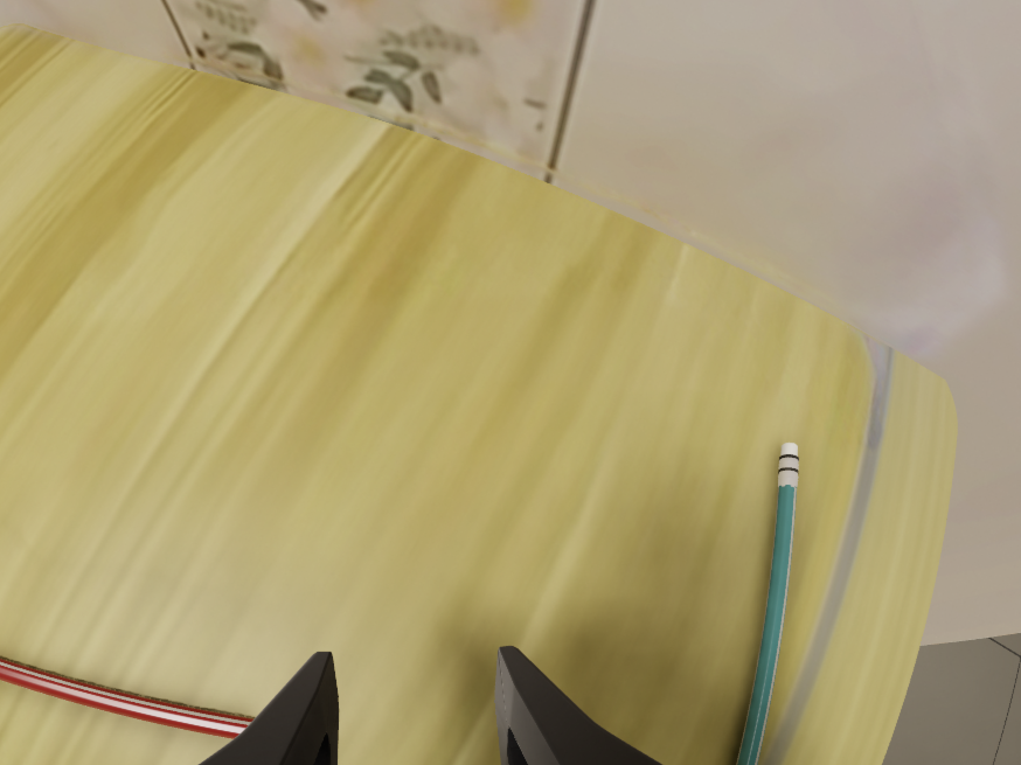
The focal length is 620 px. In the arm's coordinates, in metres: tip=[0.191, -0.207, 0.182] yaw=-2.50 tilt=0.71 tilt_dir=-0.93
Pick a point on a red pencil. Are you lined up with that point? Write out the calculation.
Red pencil: at (229, 725)
Spot straight below the gripper: (414, 660)
Error right in the image ≈ -0.056 m
Error up in the image ≈ -0.022 m
Image right, in the arm's axes = (cos(yaw), sin(yaw)) = (cos(-2.50), sin(-2.50)) = (-0.801, -0.598)
Image up, in the arm's axes = (-sin(yaw), cos(yaw)) = (0.598, -0.801)
Move = error right × image right + error up × image up = -0.056 × (-0.801, -0.598) + (-0.022) × (0.598, -0.801) = (0.032, 0.051) m
Target = tip + move = (0.191, -0.207) + (0.032, 0.051) = (0.223, -0.156) m
Distance to move = √(0.032² + 0.051²) = 0.060 m
Lined up (within 0.02 m)? 0.060 ≥ 0.02, so no
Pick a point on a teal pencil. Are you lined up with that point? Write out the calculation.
Teal pencil: at (756, 707)
Spot straight below the gripper: (414, 660)
Error right in the image ≈ 0.113 m
Error up in the image ≈ -0.028 m
Image right, in the arm's axes = (cos(yaw), sin(yaw)) = (cos(-2.50), sin(-2.50)) = (-0.801, -0.598)
Image up, in the arm's axes = (-sin(yaw), cos(yaw)) = (0.598, -0.801)
Move = error right × image right + error up × image up = 0.113 × (-0.801, -0.598) + (-0.028) × (0.598, -0.801) = (-0.107, -0.045) m
Target = tip + move = (0.191, -0.207) + (-0.107, -0.045) = (0.084, -0.252) m
Distance to move = √((-0.107)² + (-0.045)²) = 0.116 m
Lined up (within 0.02 m)? 0.116 ≥ 0.02, so no
